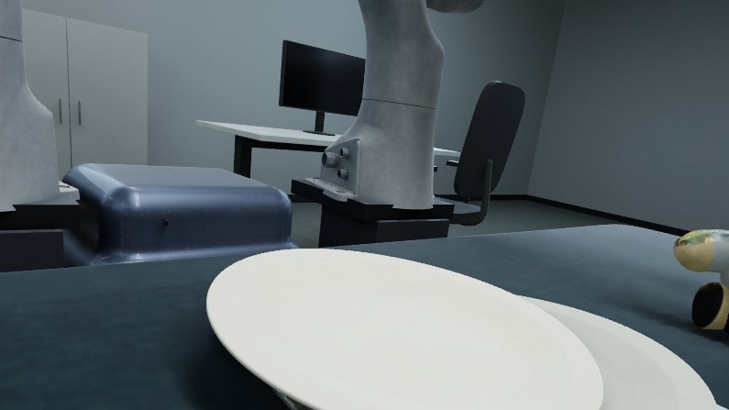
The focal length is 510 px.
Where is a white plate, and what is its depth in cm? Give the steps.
Location: (466, 388)
Edge pixels: (206, 297), (602, 402)
Span in the image = sqrt((602 - 206)^2 + (402 - 297)^2) = 410 px
True span ≈ 19.0 cm
Distance from the camera = focal length * true span / span in the image = 510 * 19.0 / 410 = 23.6 cm
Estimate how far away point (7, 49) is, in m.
0.427
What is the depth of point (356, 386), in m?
0.217
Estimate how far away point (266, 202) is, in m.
0.635
